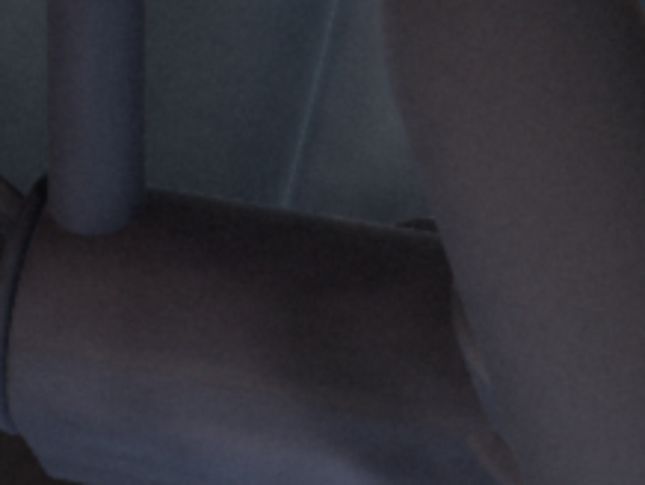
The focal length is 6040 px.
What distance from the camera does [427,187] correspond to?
42.1 cm

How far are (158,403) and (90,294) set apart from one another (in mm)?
11

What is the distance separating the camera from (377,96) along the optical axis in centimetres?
58.7

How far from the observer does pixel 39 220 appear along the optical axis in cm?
53.2

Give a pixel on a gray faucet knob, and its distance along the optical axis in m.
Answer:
(78,140), 0.524 m

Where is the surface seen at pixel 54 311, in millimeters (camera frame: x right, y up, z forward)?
(-23, -6, 529)

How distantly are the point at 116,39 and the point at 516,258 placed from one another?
0.114 metres

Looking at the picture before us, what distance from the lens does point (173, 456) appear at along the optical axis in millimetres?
534

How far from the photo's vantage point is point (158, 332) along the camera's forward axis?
527 mm

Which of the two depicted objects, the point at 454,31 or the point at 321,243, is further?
the point at 321,243

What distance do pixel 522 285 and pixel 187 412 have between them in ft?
0.402

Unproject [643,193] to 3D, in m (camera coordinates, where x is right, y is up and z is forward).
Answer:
(0.022, 0.003, 0.410)

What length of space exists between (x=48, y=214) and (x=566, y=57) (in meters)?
0.123

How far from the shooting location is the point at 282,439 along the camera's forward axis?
1.731 ft

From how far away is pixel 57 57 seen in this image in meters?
0.520

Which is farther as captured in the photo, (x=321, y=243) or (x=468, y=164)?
(x=321, y=243)

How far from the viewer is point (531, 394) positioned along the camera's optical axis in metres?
0.408
